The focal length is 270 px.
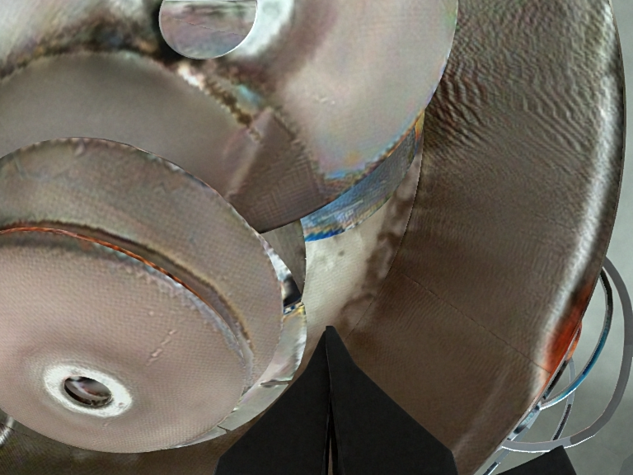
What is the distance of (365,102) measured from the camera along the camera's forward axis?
0.052 m

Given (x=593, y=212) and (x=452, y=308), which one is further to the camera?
(x=452, y=308)

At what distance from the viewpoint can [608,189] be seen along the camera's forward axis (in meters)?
0.047

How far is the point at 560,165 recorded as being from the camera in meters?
0.061

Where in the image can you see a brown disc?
(44, 173)

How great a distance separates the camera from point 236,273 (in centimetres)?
6.1

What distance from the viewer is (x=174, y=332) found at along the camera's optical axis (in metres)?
0.057

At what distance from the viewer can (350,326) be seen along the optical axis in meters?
0.130

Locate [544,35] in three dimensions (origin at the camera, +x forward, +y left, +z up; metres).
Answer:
(0.047, -0.072, 0.064)

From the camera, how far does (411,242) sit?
120 millimetres

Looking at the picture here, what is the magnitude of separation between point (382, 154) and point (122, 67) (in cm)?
5.9

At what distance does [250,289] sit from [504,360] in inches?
3.41

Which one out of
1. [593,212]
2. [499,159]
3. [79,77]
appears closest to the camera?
[79,77]

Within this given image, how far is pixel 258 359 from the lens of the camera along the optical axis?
0.257ft

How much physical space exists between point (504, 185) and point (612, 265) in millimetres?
66

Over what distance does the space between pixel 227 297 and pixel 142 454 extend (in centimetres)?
12.0

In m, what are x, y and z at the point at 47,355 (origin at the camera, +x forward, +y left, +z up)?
(0.041, 0.070, -0.030)
